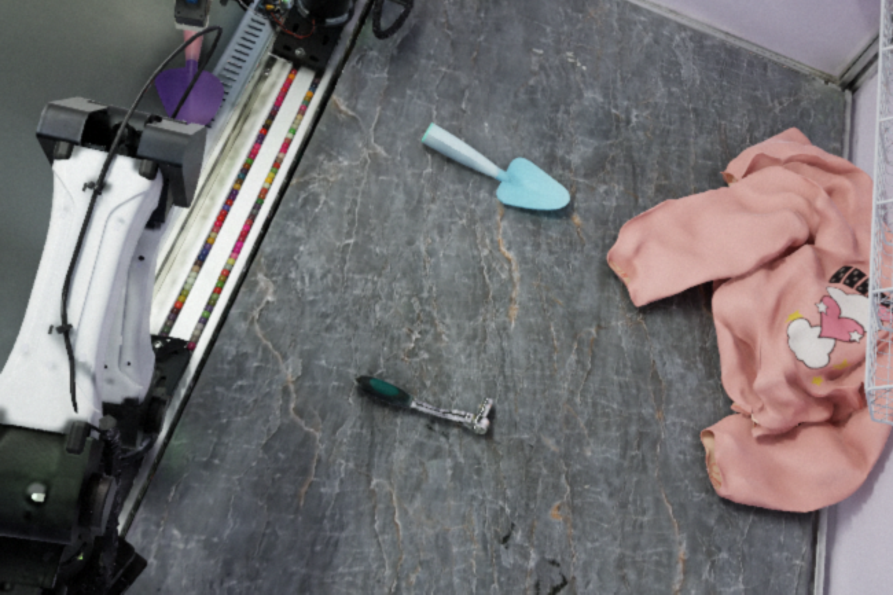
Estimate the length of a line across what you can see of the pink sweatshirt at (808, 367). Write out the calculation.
Actual size ≈ 40.8 cm
Edge pixels: (723, 187), (863, 482)
Apparent size = sqrt((863 - 723)^2 + (482 - 187)^2) = 327 px
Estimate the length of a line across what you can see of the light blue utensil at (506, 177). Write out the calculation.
Actual size ≈ 19.4 cm
Edge pixels: (424, 136), (564, 206)
Apparent size = sqrt((564 - 424)^2 + (206 - 136)^2) = 157 px
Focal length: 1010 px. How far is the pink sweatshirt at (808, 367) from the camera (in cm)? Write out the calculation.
Distance = focal length * actual size / apparent size = 1010 * 40.8 / 327 = 126.0 cm
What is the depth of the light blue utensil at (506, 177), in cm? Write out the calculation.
Distance = focal length * actual size / apparent size = 1010 * 19.4 / 157 = 124.8 cm
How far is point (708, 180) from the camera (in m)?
1.385
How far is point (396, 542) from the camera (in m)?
1.017
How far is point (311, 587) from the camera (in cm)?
97.2
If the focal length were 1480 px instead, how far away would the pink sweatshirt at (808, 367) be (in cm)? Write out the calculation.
Distance = focal length * actual size / apparent size = 1480 * 40.8 / 327 = 184.7 cm
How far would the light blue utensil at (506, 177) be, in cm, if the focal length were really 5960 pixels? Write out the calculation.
Distance = focal length * actual size / apparent size = 5960 * 19.4 / 157 = 736.5 cm
